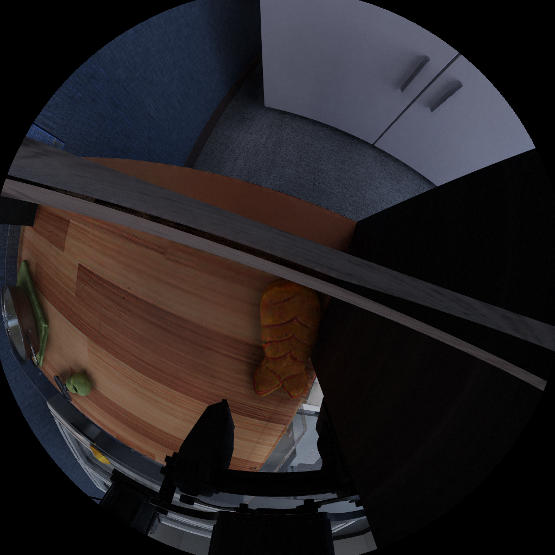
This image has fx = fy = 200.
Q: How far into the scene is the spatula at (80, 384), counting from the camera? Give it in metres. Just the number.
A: 0.099
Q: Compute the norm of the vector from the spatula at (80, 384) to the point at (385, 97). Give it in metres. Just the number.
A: 0.825
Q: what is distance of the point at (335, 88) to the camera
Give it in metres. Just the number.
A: 0.390
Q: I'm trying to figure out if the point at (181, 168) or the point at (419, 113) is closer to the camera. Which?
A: point at (181, 168)
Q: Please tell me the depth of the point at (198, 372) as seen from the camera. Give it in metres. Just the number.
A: 0.115
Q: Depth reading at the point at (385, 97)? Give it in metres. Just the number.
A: 0.345
